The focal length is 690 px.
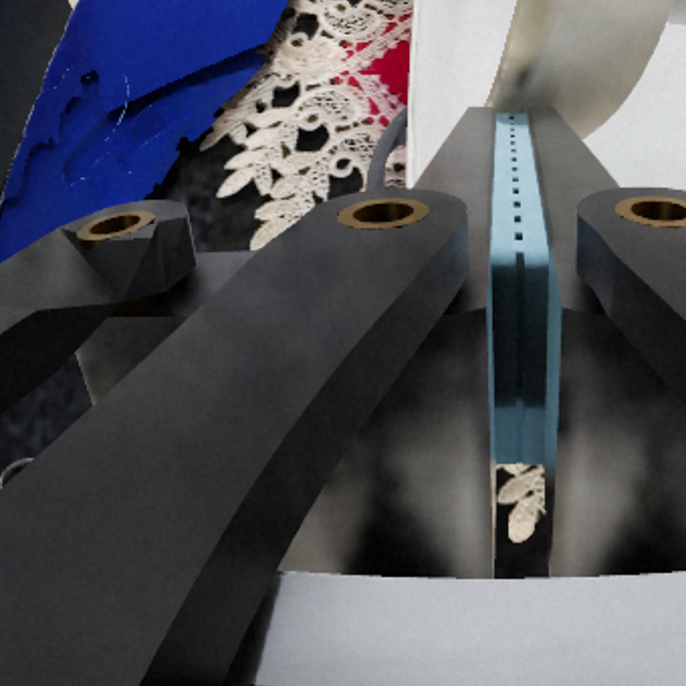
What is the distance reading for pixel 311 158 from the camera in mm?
270

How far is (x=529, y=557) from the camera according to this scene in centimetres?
21.7

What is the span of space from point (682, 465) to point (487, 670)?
2.9 cm

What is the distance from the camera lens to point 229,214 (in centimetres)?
27.0

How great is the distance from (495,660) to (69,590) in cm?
1.4

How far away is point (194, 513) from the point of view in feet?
0.070

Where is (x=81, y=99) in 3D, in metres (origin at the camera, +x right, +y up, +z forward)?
(-0.123, 0.107, 0.289)

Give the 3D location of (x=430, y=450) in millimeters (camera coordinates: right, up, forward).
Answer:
(6, -7, 46)

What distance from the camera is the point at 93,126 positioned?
0.927 feet

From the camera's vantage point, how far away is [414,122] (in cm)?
21.4

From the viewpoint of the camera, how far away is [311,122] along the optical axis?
275 mm

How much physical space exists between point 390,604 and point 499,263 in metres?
0.035

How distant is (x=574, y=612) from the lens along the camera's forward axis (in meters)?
0.022

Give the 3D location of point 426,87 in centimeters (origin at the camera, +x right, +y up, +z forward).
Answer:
(2.4, 7.9, 20.3)

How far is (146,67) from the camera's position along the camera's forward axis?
0.286 m

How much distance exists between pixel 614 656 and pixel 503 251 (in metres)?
0.038
